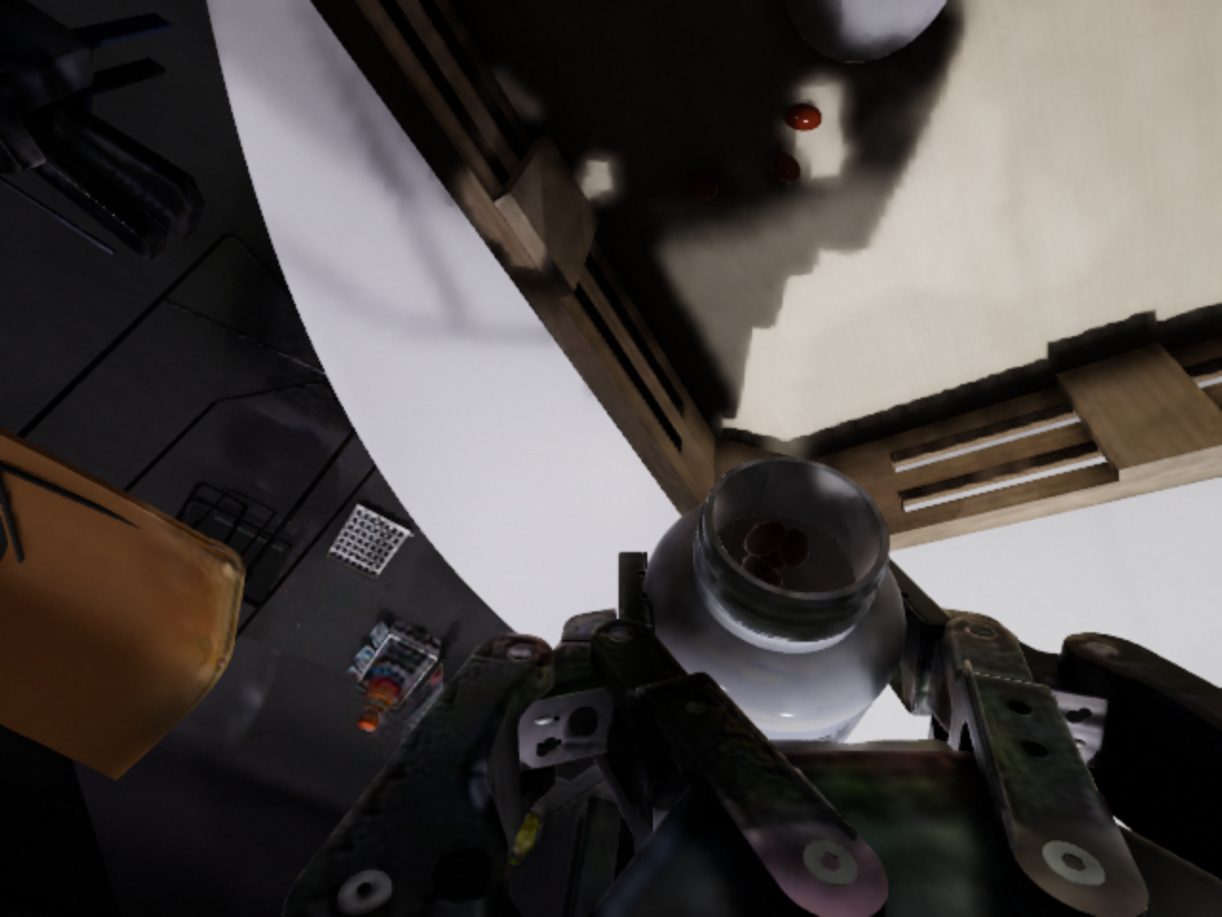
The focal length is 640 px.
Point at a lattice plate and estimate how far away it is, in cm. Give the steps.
Pixel: (386, 528)
Endpoints: (341, 527), (391, 557)
Span in pixels = √((391 - 341)² + (557 - 527)²) = 58 px
Actual span ≈ 18.1 cm
Depth = focal length · actual span / span in pixels = 640 · 18.1 / 58 = 199.7 cm
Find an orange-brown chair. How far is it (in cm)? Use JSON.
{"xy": [105, 686], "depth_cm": 111.4}
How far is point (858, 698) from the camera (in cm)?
12.1
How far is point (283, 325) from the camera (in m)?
1.57
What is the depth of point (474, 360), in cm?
25.8
